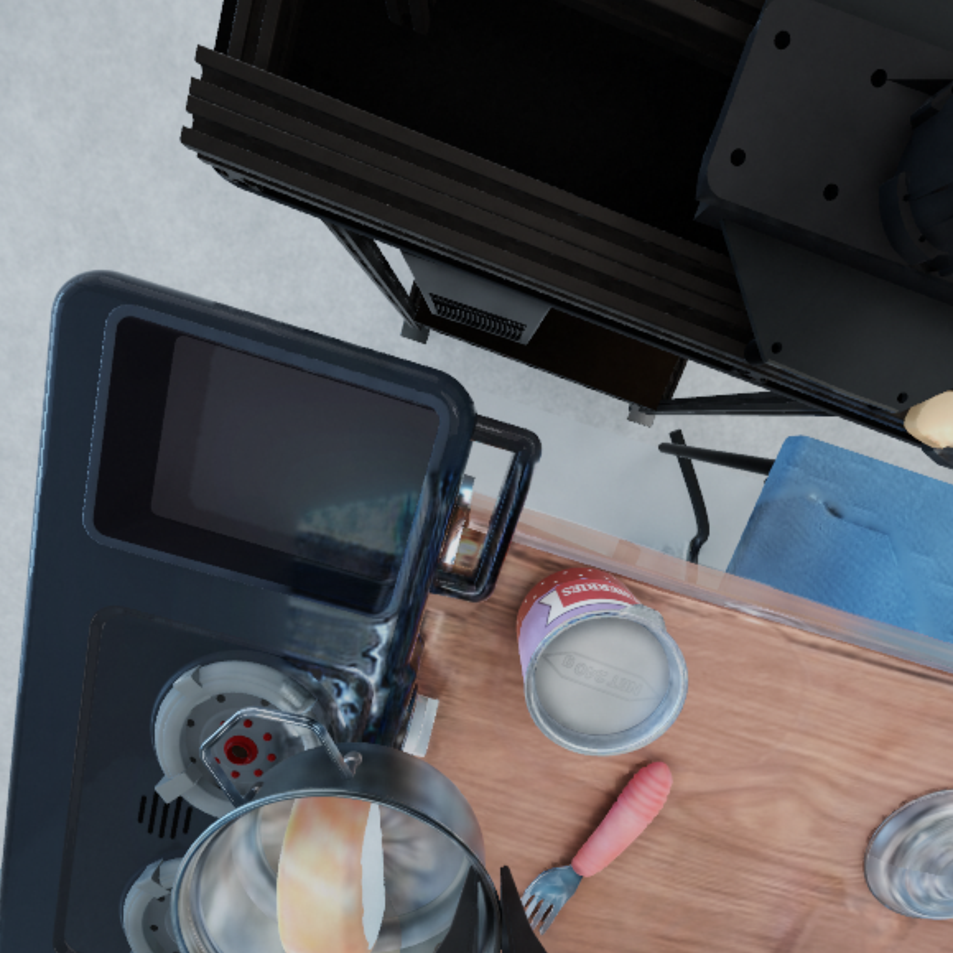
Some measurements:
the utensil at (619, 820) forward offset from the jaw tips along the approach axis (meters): 0.11
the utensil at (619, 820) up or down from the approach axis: down
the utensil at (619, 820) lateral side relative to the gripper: right
